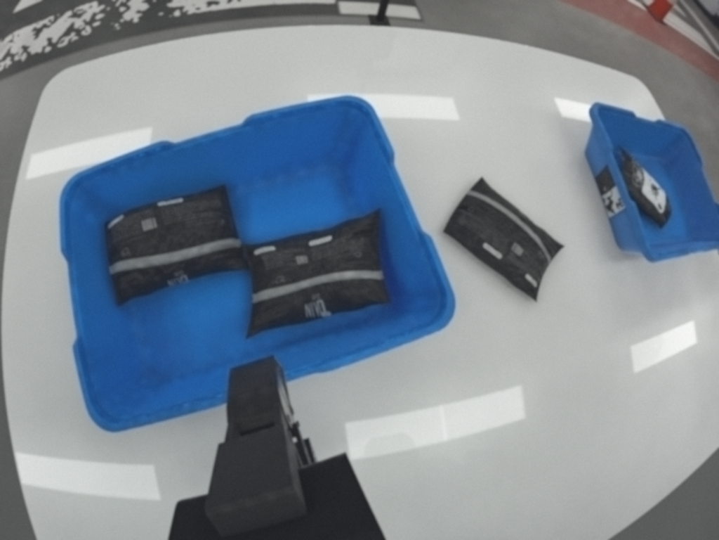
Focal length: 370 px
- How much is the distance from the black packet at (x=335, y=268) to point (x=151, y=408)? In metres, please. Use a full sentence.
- The 3D distance between the black packet at (x=335, y=268) and point (x=151, y=408) comes to 0.195 m.
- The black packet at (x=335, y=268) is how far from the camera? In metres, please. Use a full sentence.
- In this image, the depth of the black packet at (x=335, y=268) is roughly 0.313 m.
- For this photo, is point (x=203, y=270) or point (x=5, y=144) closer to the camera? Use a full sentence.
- Between point (x=203, y=270) and point (x=5, y=144), the one that comes first in depth is point (x=203, y=270).
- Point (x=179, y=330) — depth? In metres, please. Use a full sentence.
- The camera sees point (x=179, y=330) at a depth of 0.321 m.
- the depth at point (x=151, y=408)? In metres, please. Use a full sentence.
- The camera sees point (x=151, y=408) at a depth of 0.244 m.
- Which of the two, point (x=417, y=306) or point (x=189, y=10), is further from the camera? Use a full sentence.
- Of point (x=417, y=306) and point (x=189, y=10), the more remote from the camera is point (x=189, y=10).
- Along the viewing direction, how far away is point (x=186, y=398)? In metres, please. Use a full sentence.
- The scene depth at point (x=186, y=398) is 0.252 m.
